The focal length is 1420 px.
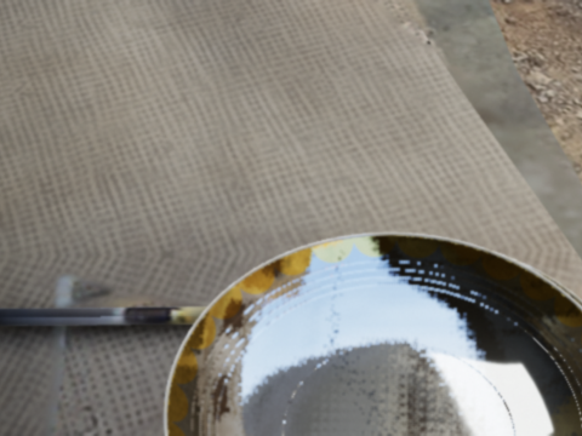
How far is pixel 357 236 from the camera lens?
69.1cm

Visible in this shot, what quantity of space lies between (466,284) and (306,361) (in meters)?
0.087

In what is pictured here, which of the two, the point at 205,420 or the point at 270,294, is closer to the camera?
the point at 205,420

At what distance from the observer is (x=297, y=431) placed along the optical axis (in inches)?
25.12

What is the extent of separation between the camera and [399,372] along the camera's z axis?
66.2cm

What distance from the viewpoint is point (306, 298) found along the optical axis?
26.77 inches

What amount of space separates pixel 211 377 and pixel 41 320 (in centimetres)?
13.6

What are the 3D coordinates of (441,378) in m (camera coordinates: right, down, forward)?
(0.070, 0.075, 0.660)

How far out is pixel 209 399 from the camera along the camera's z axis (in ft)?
2.090

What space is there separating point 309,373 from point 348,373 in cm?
1.8

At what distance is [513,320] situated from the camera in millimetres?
671

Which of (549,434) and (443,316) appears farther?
(443,316)

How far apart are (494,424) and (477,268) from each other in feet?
0.268

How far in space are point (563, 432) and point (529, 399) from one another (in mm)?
24

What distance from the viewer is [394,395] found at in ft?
2.147

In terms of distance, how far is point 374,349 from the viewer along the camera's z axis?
0.670 meters

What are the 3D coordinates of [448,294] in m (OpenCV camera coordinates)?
(0.076, 0.037, 0.683)

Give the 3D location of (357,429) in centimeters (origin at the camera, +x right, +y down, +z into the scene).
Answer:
(3.0, 9.6, 64.1)

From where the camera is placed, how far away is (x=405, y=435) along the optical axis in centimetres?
64.0

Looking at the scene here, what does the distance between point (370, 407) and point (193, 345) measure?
3.37 inches

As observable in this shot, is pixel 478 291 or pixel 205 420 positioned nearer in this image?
pixel 205 420
